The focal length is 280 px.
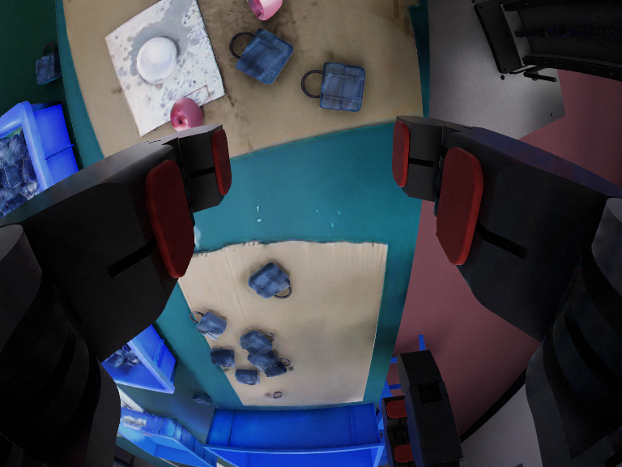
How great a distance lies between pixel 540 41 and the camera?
330 mm

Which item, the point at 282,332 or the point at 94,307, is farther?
the point at 282,332

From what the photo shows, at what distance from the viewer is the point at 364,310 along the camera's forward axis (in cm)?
37.4

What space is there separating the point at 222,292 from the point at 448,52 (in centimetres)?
61.3

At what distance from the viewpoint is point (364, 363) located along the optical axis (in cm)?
45.0

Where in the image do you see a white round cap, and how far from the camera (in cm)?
(150, 62), 19.4 cm

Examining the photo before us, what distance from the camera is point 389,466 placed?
0.915ft

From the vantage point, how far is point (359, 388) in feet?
1.654

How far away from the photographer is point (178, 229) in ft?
0.264

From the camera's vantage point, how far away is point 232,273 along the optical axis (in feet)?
1.107

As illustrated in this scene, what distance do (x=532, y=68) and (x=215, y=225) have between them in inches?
27.25

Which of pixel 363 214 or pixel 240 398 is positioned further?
pixel 240 398

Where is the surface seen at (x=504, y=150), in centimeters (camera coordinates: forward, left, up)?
(6.0, -5.2, 2.2)

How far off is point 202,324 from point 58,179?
28.2cm

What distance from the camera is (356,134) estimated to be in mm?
254

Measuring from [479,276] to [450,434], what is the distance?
237 millimetres

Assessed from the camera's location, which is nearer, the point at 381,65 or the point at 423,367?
the point at 381,65

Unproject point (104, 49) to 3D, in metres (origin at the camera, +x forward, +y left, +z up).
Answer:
(0.189, 0.213, 0.189)

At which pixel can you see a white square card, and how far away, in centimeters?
(202, 82), 21.7 centimeters
